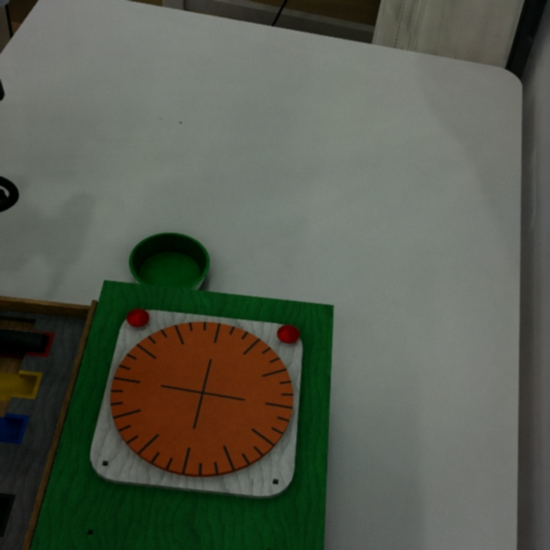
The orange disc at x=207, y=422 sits 0.57 meters from the camera.
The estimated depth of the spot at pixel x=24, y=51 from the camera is 1.02 meters.
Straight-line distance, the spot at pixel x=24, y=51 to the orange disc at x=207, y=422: 0.62 meters.
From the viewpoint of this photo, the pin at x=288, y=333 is 0.62 meters away.
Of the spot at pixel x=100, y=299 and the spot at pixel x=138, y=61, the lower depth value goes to the spot at pixel x=100, y=299.
